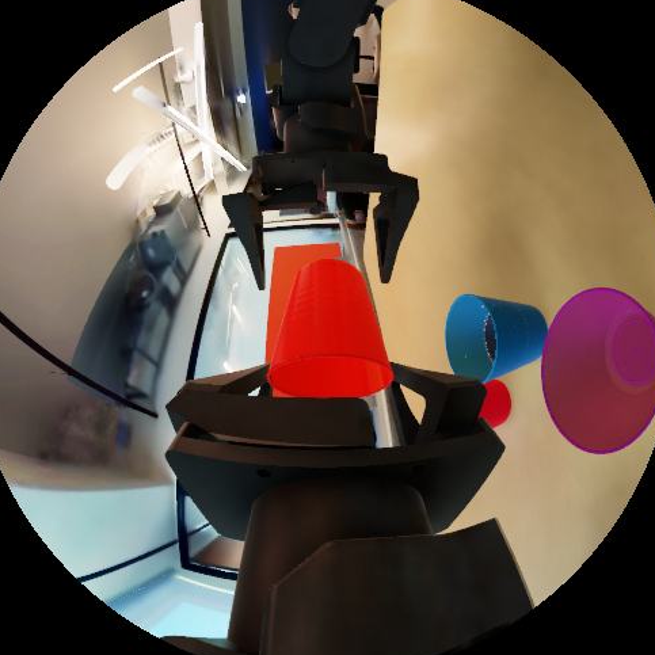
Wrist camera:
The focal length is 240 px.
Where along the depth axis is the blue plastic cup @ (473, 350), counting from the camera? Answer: 20.9 cm or so.
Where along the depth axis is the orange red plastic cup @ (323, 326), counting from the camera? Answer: 12.5 cm or so.
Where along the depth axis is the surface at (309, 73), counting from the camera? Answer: 11.6 cm or so.
